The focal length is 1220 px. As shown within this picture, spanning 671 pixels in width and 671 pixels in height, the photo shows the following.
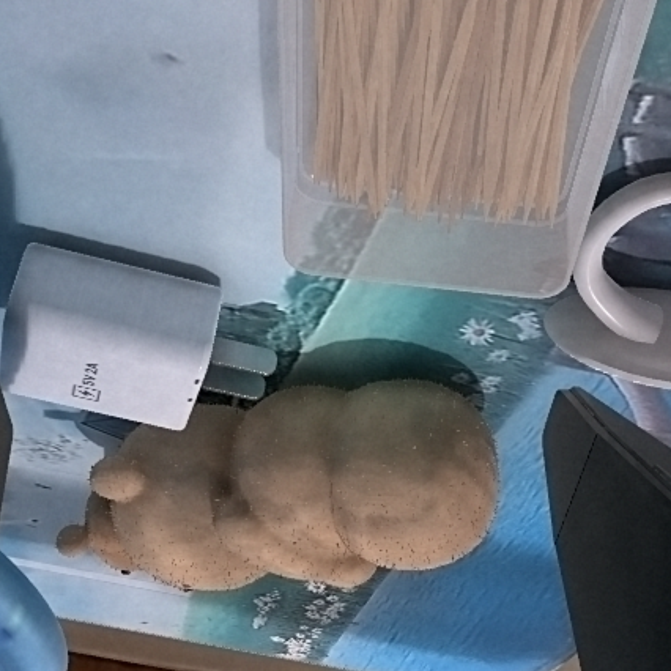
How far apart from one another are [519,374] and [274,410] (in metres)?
0.062

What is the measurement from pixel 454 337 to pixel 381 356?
2.1 centimetres

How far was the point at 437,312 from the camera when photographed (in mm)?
286

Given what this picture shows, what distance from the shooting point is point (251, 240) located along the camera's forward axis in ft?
0.883

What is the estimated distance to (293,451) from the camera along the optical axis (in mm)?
300

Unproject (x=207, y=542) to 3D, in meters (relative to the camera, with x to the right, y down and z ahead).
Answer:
(-0.033, 0.052, 0.313)

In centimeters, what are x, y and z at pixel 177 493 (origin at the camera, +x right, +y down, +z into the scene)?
(-4.0, 3.9, 31.2)

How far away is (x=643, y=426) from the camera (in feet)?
1.052

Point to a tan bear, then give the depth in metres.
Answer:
(221, 495), 0.312 metres

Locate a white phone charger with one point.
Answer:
(153, 355)

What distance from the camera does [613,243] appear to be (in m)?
0.256

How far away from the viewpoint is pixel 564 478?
144 millimetres

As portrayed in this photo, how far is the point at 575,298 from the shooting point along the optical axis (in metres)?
0.265

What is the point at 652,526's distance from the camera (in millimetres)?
113
